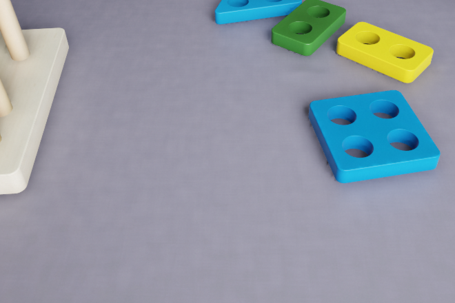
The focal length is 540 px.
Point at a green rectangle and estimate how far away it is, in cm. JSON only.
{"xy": [303, 19], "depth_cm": 30.4}
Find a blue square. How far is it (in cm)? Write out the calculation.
Position in the image: (344, 170)
Opposite edges: (319, 143), (423, 127)
Span in the image = sqrt((423 - 319)^2 + (143 - 127)^2) = 105 px
Physical span: about 4.6 cm
Distance from the camera = focal length * physical span / span in the image = 540 * 4.6 / 105 = 23.7 cm
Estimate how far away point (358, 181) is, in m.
0.223
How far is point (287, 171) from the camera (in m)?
0.229
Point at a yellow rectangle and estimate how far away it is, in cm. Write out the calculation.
Position in the image: (349, 44)
Opposite edges: (341, 35), (426, 68)
Span in the image = sqrt((426 - 341)^2 + (68 - 35)^2) = 91 px
Physical span: about 4.6 cm
Distance from the camera = focal length * physical span / span in the image = 540 * 4.6 / 91 = 27.3 cm
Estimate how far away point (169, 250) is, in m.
0.200
